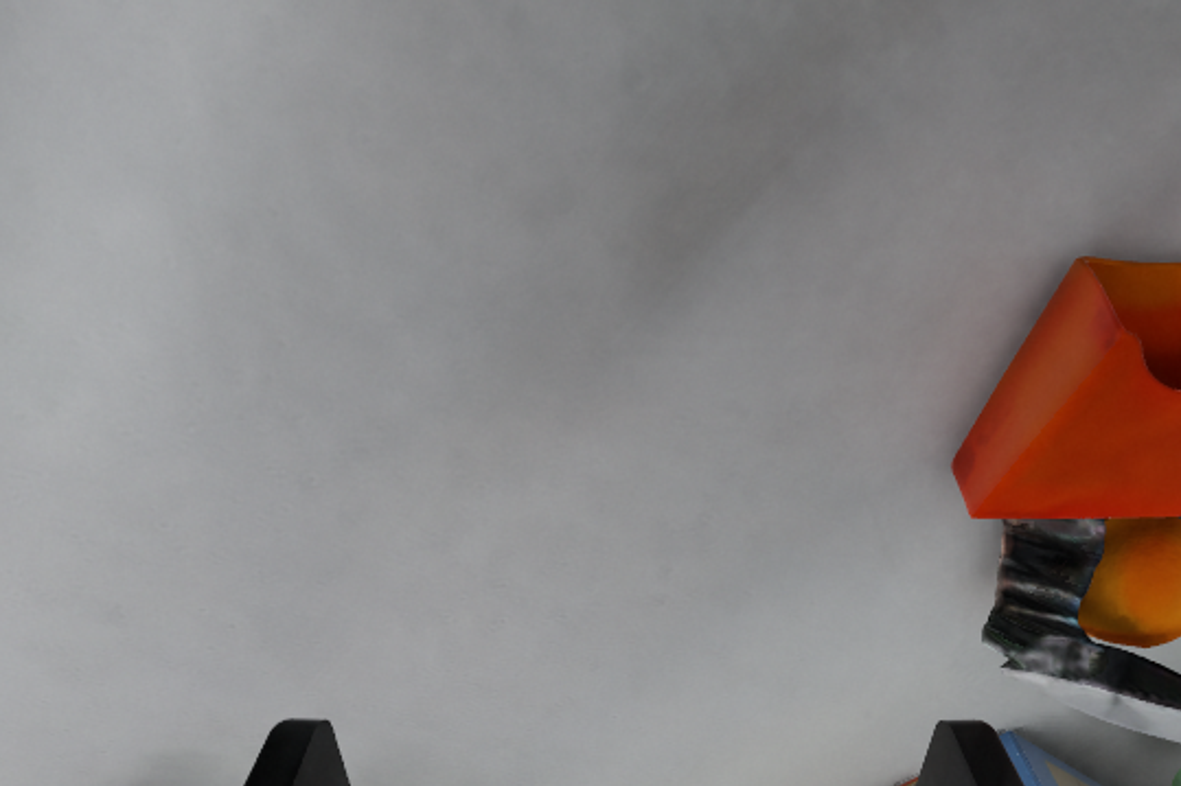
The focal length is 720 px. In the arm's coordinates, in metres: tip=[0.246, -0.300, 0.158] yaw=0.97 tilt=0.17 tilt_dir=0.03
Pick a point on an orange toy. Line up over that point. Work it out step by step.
Orange toy: at (1111, 594)
Spot straight below the gripper: (595, 403)
Error right in the picture ≈ 0.141 m
Error up in the picture ≈ -0.055 m
Picture right, in the arm's axes = (cos(yaw), sin(yaw)) = (cos(0.97), sin(0.97)) = (0.565, 0.825)
Picture up, in the arm's axes = (-sin(yaw), cos(yaw)) = (-0.825, 0.565)
Move = error right × picture right + error up × picture up = 0.141 × (0.565, 0.825) + (-0.055) × (-0.825, 0.565) = (0.125, 0.085) m
New position = tip + move = (0.246, -0.300) + (0.125, 0.085) = (0.371, -0.215) m
Distance to move = √(0.125² + 0.085²) = 0.151 m
Lined up before moving (within 0.02 m)? 0.151 ≥ 0.02, so no
